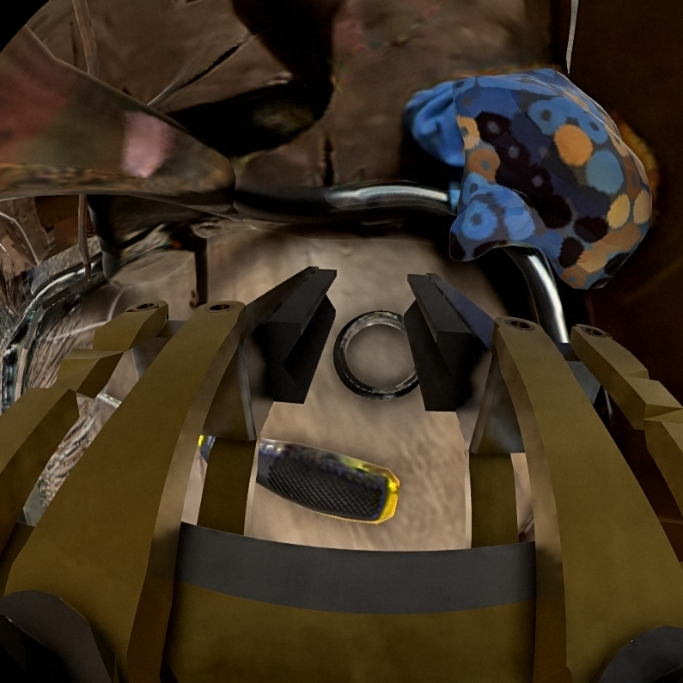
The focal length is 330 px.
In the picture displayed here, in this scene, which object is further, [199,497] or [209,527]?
[199,497]

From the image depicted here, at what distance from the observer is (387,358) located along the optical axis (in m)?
0.20

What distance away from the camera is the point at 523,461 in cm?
18.2

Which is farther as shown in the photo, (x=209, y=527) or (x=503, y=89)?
(x=503, y=89)

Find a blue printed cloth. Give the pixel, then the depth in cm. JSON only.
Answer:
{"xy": [526, 192], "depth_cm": 17.1}

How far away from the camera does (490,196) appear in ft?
0.54

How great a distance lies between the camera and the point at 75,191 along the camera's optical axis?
79mm

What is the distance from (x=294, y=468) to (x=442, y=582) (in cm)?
15.4

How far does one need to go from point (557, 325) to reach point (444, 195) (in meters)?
0.11

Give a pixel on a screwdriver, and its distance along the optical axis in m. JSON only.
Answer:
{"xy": [346, 476], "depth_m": 0.156}

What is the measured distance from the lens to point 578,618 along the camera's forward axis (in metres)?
0.009

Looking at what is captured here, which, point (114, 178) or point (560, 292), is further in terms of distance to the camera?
point (560, 292)

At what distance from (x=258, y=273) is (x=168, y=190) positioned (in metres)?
0.10

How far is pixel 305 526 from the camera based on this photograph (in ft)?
0.57

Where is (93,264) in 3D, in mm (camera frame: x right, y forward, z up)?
(-204, 209, 63)

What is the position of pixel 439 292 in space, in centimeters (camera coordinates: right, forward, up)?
(3.1, 9.8, 1.6)

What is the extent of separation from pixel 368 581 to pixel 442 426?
0.608 feet

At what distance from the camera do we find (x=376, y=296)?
0.21 m

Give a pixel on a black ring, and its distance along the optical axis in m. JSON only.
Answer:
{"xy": [367, 393], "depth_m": 0.189}

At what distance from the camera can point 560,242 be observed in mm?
171
